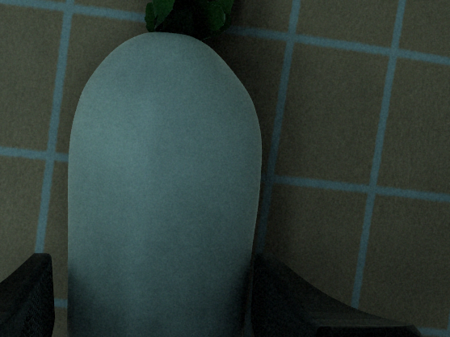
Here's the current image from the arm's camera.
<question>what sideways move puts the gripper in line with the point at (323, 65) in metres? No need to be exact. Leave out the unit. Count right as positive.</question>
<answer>+0.06</answer>
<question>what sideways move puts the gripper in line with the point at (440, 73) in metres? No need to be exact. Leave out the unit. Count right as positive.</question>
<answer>+0.11</answer>
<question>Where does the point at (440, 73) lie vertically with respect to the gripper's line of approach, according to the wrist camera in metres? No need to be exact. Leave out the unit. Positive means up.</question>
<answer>+0.06</answer>
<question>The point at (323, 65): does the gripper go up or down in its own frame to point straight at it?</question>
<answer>up</answer>
